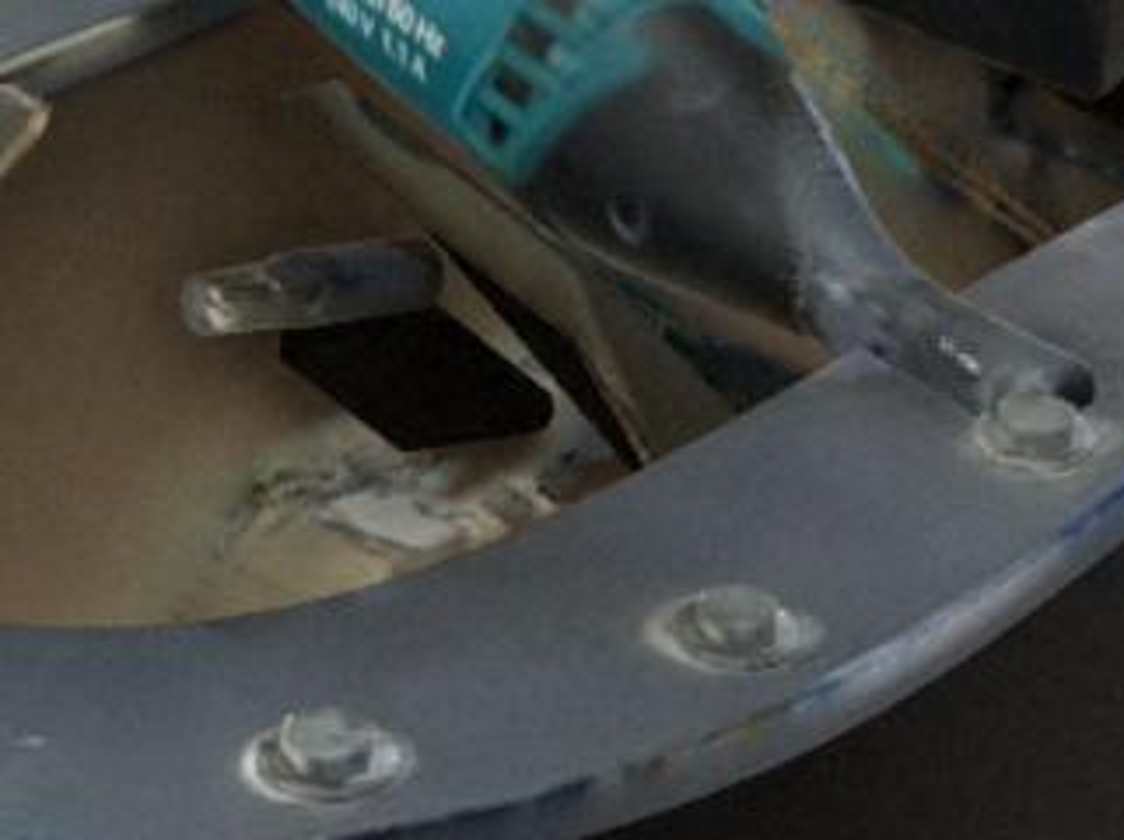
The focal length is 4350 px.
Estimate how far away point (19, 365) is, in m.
0.700
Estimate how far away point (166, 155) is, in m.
0.719
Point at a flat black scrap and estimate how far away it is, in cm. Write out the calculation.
Position in the image: (372, 379)
Endpoints: (406, 312), (428, 447)
Size in pixels = √((428 − 406)² + (447 − 312)²) = 137 px
Physical size ≈ 2.4 cm
Distance = focal length × physical size / size in pixels = 4350 × 2.4 / 137 = 76.2 cm
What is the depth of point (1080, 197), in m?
0.816
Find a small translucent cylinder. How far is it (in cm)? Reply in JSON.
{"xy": [323, 274], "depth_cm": 72.4}
